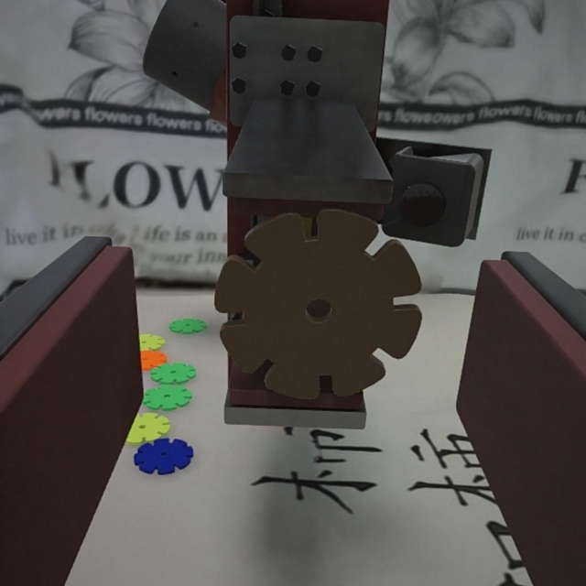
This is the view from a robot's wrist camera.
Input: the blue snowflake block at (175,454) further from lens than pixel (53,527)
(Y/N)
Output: Y
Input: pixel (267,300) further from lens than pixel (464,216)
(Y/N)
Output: N
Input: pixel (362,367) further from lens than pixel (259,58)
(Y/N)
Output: N
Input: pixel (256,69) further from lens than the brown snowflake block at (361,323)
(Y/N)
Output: Y
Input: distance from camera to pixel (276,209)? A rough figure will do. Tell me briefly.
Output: The camera is 9 cm from pixel (276,209).
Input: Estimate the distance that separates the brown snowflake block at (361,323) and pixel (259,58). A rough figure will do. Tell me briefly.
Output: I'd say 8 cm.
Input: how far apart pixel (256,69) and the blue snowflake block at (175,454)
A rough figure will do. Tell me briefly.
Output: My estimate is 24 cm.
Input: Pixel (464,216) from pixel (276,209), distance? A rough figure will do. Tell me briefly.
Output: ~9 cm
